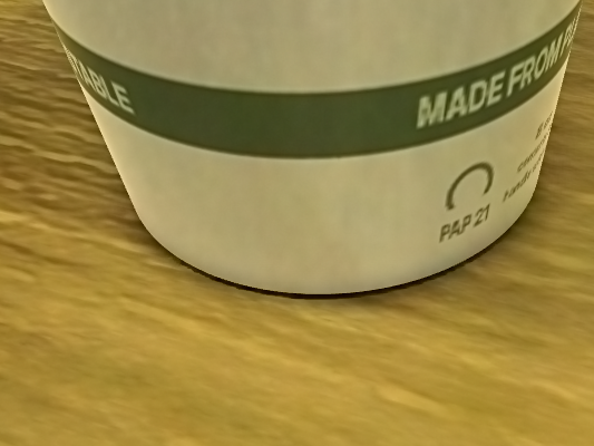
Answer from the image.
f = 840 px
<question>How far from the camera would you say the surface at (71, 380) is, in centimeters?</question>
<answer>~10.1 cm</answer>
<question>Along the viewing direction, how far away is the surface at (514, 436), in centimeters?</question>
<answer>~8.8 cm</answer>
<question>What depth does the camera see the surface at (453, 141) at, in centimeters?</question>
<answer>~9.1 cm</answer>
<question>Is it more than 20 cm from the camera to the surface at (464, 306)? (Y/N)</question>
<answer>N</answer>
<question>What's the distance from my viewpoint to the surface at (157, 134), in centimeters?</question>
<answer>~9.5 cm</answer>
<question>the depth at the surface at (547, 294), in centimeters?</question>
<answer>~10.3 cm</answer>
